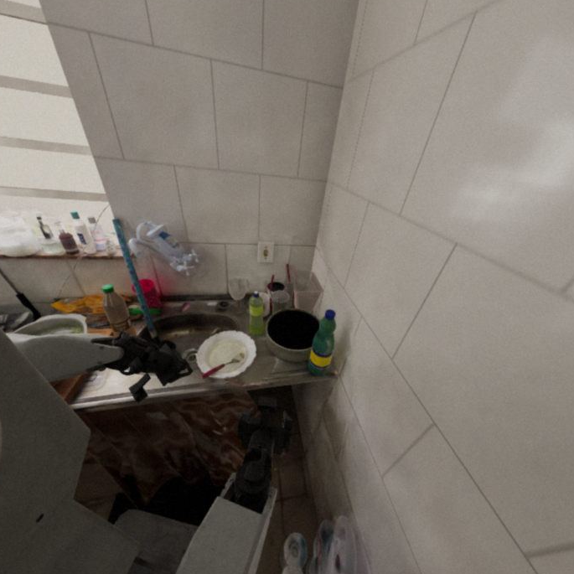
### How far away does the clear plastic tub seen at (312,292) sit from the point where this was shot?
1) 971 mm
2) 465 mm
1

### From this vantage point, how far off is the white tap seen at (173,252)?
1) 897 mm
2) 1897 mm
1

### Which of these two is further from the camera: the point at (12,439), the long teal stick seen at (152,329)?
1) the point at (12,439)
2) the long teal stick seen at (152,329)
2

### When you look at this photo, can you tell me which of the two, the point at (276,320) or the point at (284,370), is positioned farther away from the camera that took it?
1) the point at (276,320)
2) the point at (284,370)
1

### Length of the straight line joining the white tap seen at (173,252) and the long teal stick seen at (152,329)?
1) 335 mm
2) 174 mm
1

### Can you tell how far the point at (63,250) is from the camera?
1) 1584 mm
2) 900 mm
2

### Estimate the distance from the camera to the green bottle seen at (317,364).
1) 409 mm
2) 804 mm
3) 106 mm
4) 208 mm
2

